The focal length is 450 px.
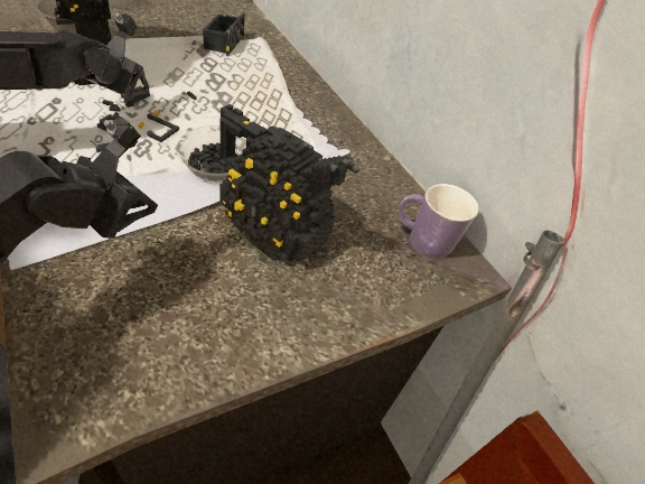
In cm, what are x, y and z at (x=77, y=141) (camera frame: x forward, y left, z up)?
(87.0, 48.0, 19.6)

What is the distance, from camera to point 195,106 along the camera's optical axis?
1.014m

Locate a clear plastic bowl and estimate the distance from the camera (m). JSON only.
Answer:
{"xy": [187, 143], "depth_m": 0.874}

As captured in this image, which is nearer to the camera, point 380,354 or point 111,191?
point 111,191

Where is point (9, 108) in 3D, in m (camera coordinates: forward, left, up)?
(0.907, 0.644, 0.275)

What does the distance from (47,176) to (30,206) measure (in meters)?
0.036

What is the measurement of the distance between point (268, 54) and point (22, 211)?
2.971 ft

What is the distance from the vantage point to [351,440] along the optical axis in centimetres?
132.8

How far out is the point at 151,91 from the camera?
103.0cm

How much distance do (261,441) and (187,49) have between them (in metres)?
0.992

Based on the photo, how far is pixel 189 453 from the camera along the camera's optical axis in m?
0.850

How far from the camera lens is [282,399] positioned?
2.809 feet

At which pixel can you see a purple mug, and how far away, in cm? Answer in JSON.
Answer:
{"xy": [450, 222], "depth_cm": 74.2}

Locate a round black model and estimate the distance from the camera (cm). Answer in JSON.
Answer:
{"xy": [300, 205], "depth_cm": 67.9}

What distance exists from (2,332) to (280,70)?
3.801 ft

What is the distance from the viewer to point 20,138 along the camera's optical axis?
0.850 metres

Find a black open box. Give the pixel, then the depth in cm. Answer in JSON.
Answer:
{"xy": [225, 26], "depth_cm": 127.0}

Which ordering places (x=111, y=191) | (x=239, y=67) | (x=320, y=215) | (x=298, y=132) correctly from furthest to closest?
1. (x=239, y=67)
2. (x=298, y=132)
3. (x=320, y=215)
4. (x=111, y=191)

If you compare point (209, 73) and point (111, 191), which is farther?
point (209, 73)

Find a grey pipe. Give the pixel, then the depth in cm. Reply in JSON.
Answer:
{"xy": [483, 363], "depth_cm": 86.5}

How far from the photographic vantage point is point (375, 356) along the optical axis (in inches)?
35.72

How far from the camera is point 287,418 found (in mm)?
946
